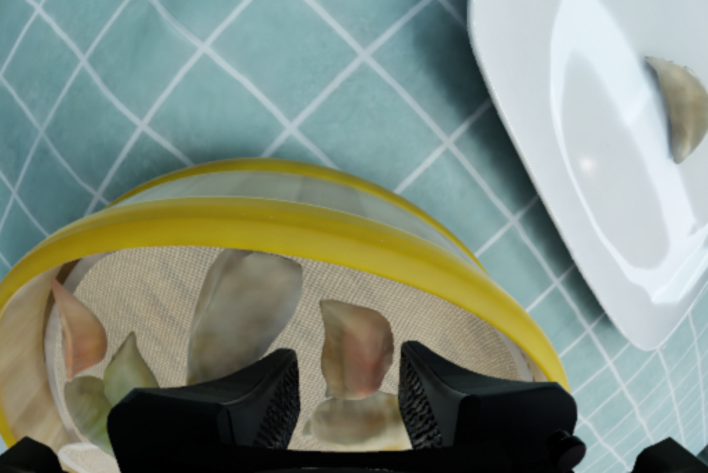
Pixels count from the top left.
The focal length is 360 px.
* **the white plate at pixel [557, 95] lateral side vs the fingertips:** right
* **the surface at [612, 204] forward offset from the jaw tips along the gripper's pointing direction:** 31 mm
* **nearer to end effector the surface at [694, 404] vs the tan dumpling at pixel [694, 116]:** the tan dumpling at pixel [694, 116]
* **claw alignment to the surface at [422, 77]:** right 27 mm / up 107 mm
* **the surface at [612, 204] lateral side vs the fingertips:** right
